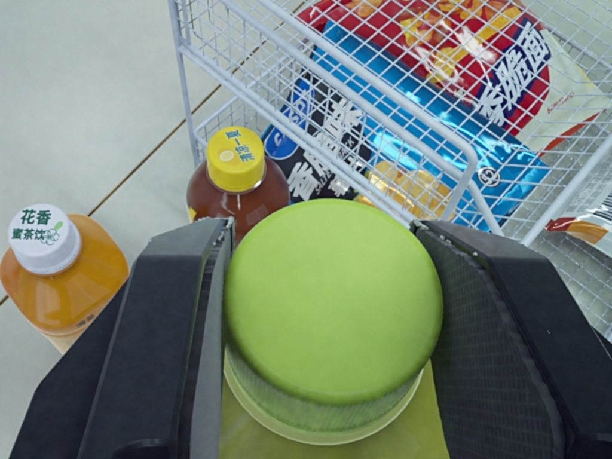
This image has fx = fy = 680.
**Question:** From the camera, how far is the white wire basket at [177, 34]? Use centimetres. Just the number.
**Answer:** 36.5

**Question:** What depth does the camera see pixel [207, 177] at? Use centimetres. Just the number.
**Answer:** 36.0

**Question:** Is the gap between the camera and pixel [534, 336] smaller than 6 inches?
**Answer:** Yep.

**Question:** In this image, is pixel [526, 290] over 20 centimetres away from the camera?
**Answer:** Nope.

